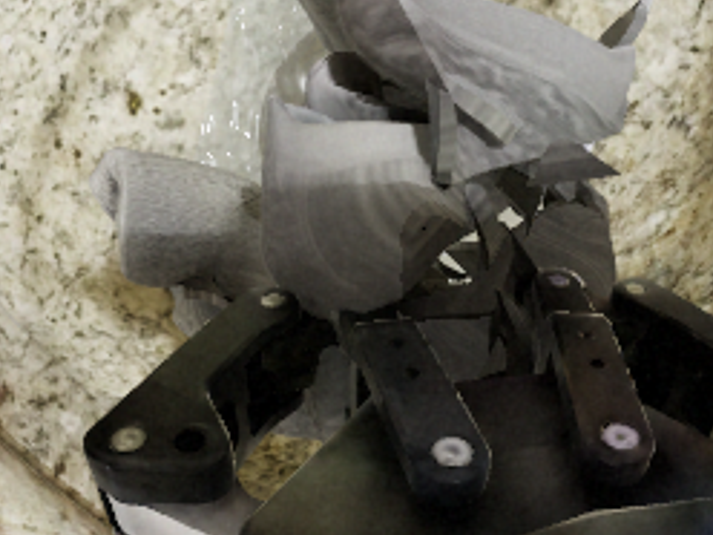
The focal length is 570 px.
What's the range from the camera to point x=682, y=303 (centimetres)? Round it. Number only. 12
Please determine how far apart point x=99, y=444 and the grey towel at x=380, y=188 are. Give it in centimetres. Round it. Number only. 7
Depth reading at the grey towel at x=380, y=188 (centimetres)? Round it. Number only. 11
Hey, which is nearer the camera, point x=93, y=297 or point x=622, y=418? point x=622, y=418
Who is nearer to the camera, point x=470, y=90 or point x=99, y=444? point x=99, y=444
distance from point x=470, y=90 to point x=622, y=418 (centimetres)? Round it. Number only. 7
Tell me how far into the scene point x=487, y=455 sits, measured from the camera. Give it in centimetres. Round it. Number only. 7
